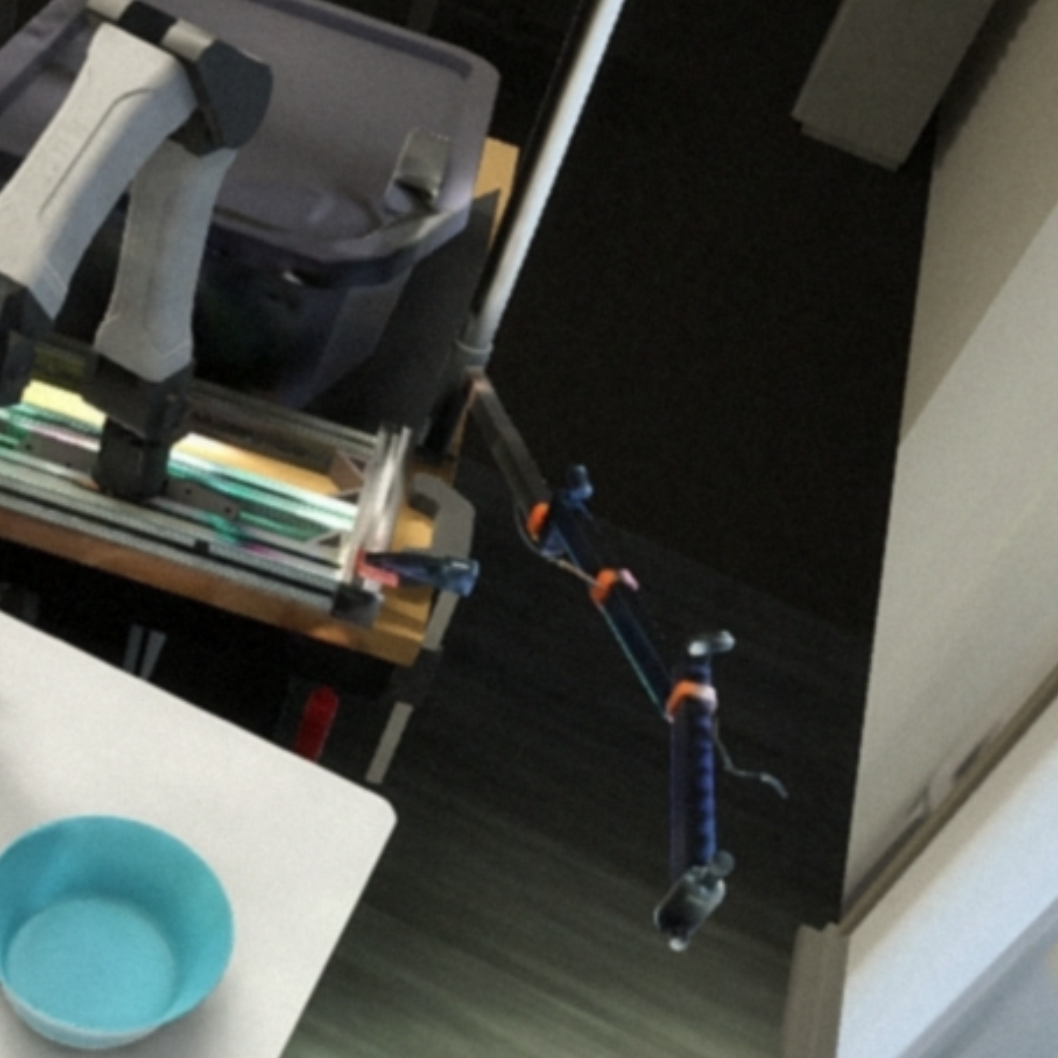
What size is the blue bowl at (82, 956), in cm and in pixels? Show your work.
Actual span ≈ 16.2 cm
Edge pixels: (0, 980), (209, 867)
Span in pixels = √((209 − 0)² + (980 − 867)²) = 238 px
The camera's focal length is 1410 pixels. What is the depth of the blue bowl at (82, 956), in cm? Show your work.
Depth = focal length × actual span ÷ span in pixels = 1410 × 16.2 ÷ 238 = 96.0 cm
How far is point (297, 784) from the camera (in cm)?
118.2
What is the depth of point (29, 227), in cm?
89.6
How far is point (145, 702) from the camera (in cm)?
120.3
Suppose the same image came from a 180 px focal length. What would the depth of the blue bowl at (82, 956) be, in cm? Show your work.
Depth = focal length × actual span ÷ span in pixels = 180 × 16.2 ÷ 238 = 12.3 cm
